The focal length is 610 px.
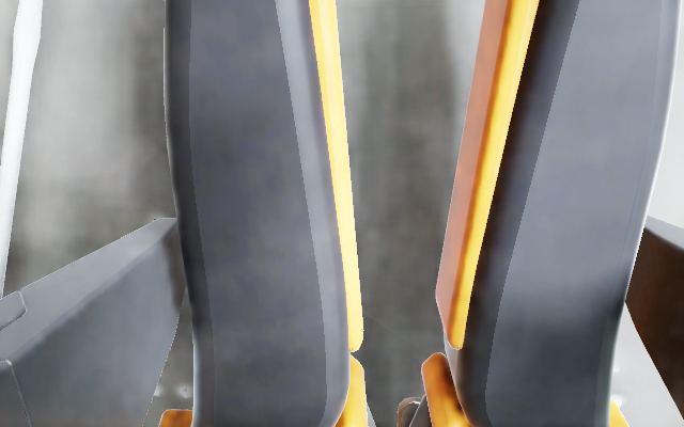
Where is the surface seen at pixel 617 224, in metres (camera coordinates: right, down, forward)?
(0.041, 0.002, 0.091)

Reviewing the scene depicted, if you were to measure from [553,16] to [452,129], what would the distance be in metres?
0.051

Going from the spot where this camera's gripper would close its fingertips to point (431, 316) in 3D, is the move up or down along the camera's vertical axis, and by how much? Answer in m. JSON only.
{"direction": "down", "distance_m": 0.020}

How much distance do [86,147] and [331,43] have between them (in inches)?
2.77

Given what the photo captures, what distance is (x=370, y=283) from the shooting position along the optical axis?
0.144m

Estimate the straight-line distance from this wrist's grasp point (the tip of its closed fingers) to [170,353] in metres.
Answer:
0.070

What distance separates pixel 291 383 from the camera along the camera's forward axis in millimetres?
104

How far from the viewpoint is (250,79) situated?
0.260ft

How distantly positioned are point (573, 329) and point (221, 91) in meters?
0.067

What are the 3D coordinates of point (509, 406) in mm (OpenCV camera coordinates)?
(30, 34, 108)

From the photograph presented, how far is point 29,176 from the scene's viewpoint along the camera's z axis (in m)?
0.130

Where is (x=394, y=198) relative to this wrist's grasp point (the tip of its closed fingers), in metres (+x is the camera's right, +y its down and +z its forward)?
(0.003, -0.009, 0.021)

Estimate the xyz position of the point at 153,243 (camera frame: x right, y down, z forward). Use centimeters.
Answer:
(-2.9, 0.5, 9.5)

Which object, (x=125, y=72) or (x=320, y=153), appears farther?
(x=125, y=72)

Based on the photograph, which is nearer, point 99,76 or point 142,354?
point 142,354

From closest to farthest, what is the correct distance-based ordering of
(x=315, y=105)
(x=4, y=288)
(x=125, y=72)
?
(x=315, y=105) → (x=125, y=72) → (x=4, y=288)

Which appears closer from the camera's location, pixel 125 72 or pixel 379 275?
pixel 125 72

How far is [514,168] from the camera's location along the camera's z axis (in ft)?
0.286

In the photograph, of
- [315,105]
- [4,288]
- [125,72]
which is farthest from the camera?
[4,288]

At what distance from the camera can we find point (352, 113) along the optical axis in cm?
12.6

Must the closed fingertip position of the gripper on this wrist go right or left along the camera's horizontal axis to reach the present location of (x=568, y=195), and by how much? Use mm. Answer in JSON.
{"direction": "right", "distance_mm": 24}

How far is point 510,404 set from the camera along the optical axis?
107mm

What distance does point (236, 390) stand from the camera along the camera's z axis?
0.104 meters

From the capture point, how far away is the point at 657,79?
0.265 feet

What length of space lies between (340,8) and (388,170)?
3.5 centimetres

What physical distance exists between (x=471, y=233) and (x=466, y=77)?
0.042 m
